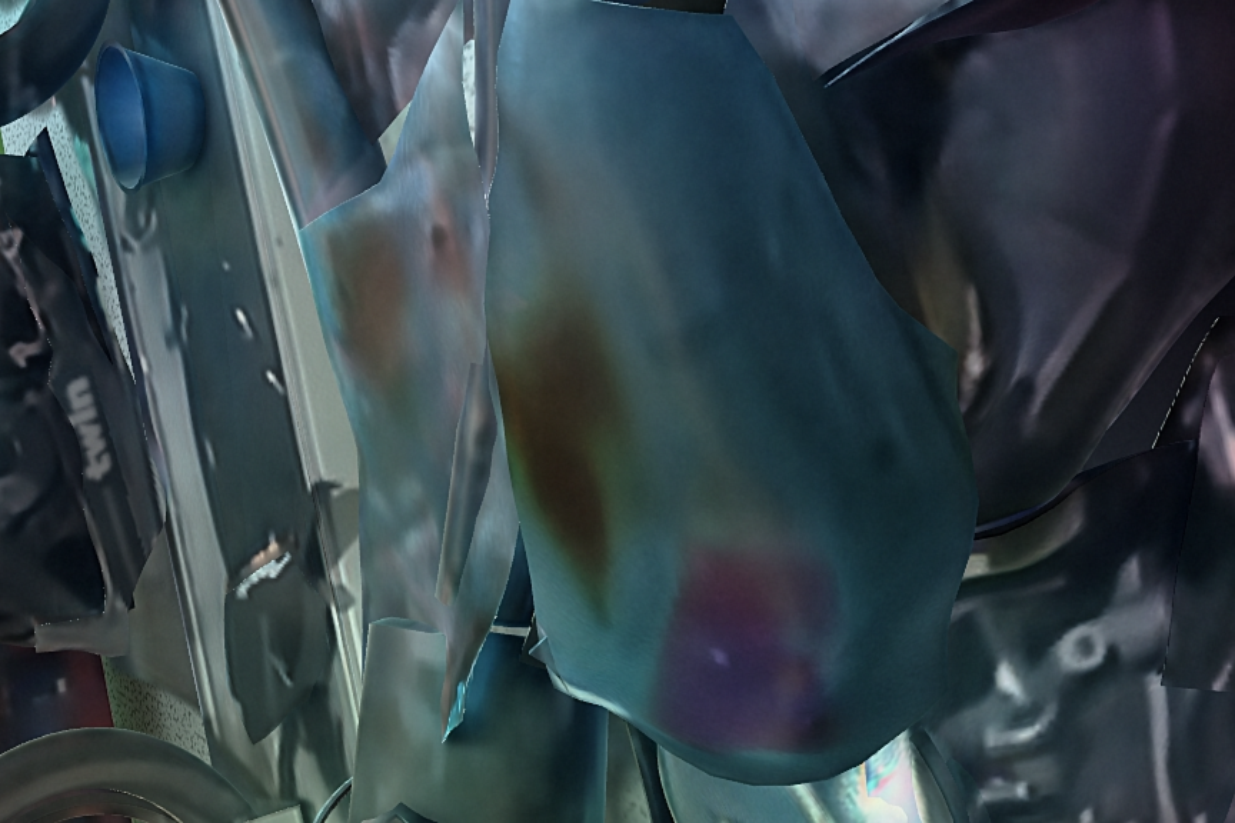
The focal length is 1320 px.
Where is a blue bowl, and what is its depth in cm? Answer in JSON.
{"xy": [139, 139], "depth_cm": 184.5}
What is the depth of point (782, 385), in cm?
18.0
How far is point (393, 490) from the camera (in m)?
0.26
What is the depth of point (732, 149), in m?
0.19
